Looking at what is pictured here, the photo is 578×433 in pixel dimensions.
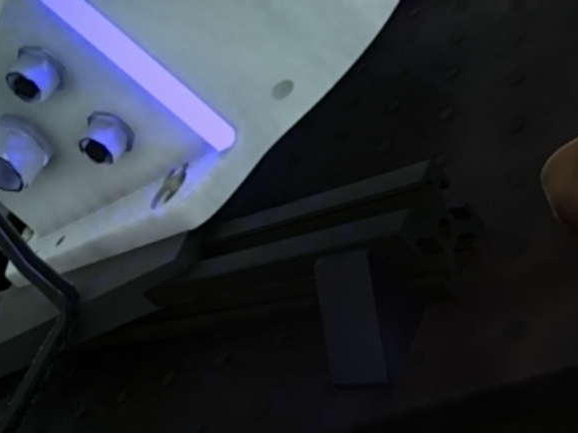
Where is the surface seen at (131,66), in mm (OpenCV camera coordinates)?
(-47, -45, 222)

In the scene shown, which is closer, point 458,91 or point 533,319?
point 533,319

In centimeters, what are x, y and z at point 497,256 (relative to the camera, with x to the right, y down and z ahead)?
(5.0, 1.0, 17.4)

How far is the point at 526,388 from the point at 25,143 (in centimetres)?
19.5

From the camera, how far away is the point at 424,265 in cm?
17.6

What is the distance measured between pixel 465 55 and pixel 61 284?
16.4cm

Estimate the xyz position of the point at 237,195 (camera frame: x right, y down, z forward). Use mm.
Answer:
(-18, -7, 261)

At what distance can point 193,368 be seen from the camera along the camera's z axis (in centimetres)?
23.8

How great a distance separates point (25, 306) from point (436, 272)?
19.2cm

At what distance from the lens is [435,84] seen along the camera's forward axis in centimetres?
26.2

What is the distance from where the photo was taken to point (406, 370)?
6.60 inches

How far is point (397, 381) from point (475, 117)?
0.316ft

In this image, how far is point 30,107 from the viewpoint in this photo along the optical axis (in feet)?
0.862

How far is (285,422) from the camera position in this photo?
0.608ft

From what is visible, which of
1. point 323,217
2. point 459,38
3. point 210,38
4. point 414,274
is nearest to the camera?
point 414,274

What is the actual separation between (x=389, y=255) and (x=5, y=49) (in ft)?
0.500

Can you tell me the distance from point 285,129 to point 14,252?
0.325ft

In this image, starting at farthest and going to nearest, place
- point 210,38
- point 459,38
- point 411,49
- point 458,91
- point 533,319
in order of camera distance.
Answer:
point 411,49 → point 459,38 → point 458,91 → point 210,38 → point 533,319

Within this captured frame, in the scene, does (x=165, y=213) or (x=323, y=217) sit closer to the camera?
(x=323, y=217)

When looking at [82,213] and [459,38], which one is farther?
[82,213]

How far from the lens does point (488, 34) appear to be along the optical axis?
26.0cm

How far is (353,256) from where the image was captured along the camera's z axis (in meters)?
0.172

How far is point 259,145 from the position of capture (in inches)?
9.28
